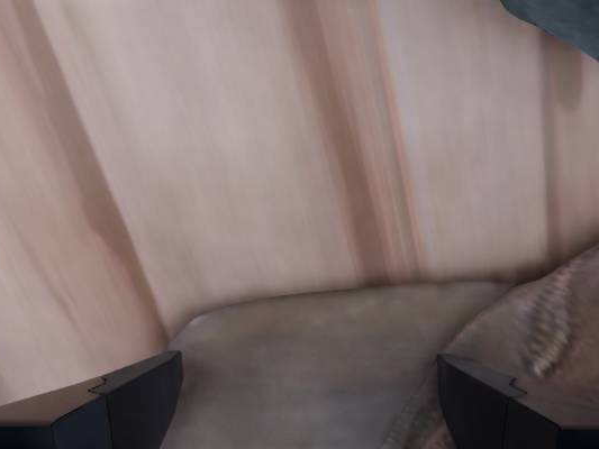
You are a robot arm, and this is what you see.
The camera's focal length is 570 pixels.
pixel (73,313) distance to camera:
20.3 cm
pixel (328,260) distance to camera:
19.2 cm
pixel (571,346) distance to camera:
16.7 cm
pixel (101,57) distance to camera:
16.7 cm
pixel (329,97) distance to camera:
17.0 cm
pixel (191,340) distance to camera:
19.2 cm
